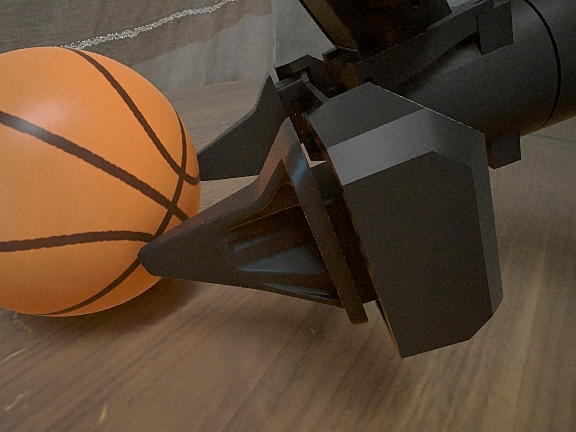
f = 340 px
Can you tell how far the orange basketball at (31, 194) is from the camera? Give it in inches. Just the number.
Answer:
3.8
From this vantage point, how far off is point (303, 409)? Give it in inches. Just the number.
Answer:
5.2
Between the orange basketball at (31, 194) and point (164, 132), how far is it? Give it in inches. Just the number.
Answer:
2.0
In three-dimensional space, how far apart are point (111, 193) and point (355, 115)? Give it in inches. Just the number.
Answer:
3.2
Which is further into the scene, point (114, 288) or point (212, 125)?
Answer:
point (212, 125)
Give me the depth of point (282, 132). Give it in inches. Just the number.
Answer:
3.7
